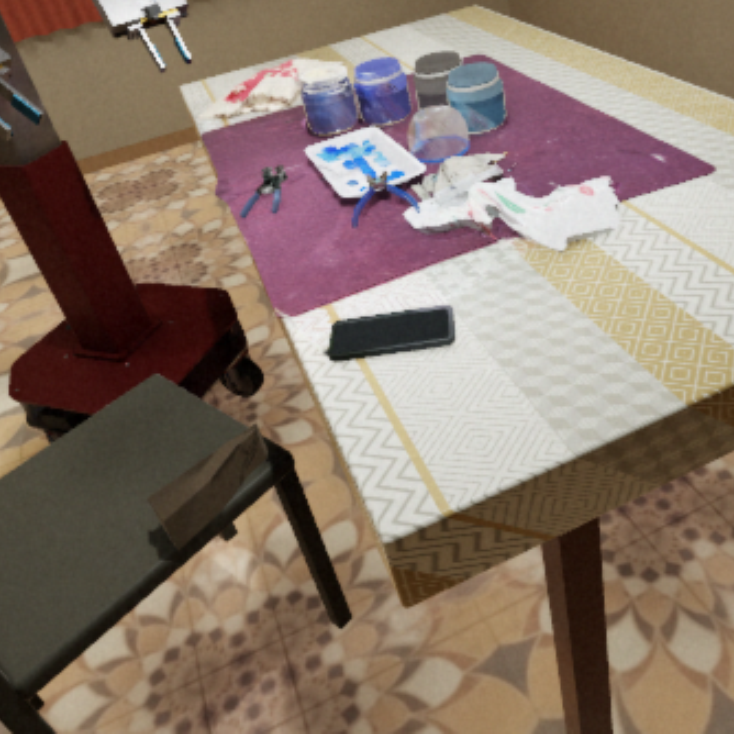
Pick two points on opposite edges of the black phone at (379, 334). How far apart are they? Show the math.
Actual size: about 15.9 cm
Edge pixels: (329, 342), (454, 324)
Size in the image = sqrt((454 - 329)^2 + (342 - 324)^2) = 126 px
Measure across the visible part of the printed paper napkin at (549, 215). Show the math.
Actual size: about 22.5 cm
Edge pixels: (466, 220), (617, 212)
Size in the image = sqrt((617 - 466)^2 + (220 - 212)^2) = 151 px
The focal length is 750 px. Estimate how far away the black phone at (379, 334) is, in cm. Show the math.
Depth = focal length * actual size / size in the image = 750 * 15.9 / 126 = 94.6 cm
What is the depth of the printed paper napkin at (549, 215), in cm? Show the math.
Depth = focal length * actual size / size in the image = 750 * 22.5 / 151 = 111.8 cm
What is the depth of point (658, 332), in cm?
87.3
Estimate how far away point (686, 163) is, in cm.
120.8
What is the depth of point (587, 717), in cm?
111.5
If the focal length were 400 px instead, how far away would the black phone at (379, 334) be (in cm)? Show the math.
Depth = focal length * actual size / size in the image = 400 * 15.9 / 126 = 50.5 cm
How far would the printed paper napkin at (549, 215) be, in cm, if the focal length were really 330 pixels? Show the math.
Depth = focal length * actual size / size in the image = 330 * 22.5 / 151 = 49.2 cm
